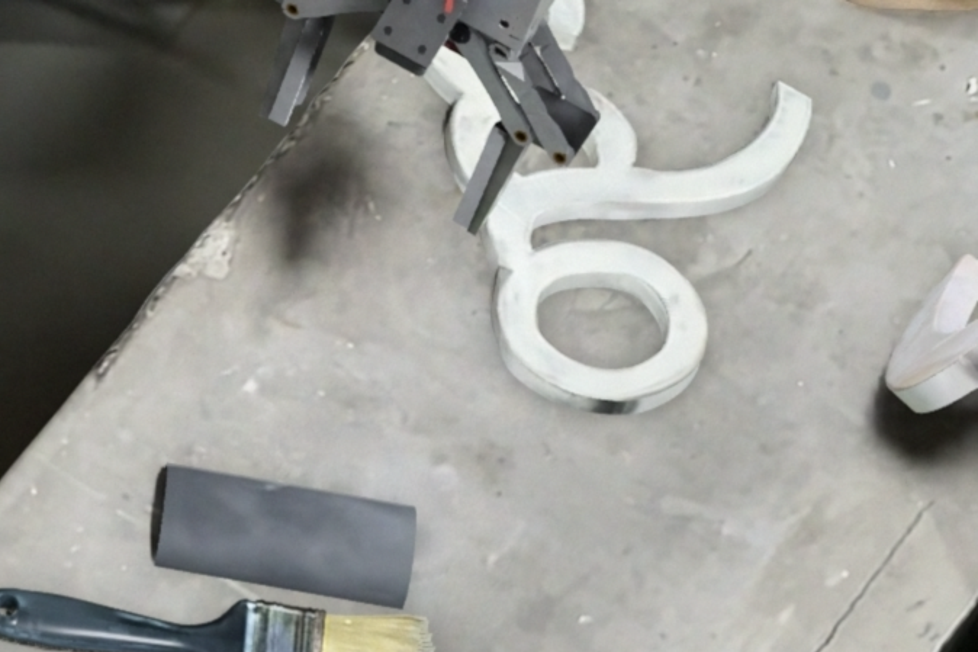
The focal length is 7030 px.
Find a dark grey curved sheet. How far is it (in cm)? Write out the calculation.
Position in the image: (283, 517)
Opposite edges: (162, 514), (413, 558)
Size in the image = √((413 - 162)² + (558 - 514)²) = 255 px
True size ≈ 11.4 cm
Depth = focal length · true size / size in the image = 7030 · 11.4 / 255 = 314.3 cm
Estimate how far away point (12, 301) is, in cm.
385.5
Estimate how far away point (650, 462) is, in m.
3.21
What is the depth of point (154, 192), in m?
3.91
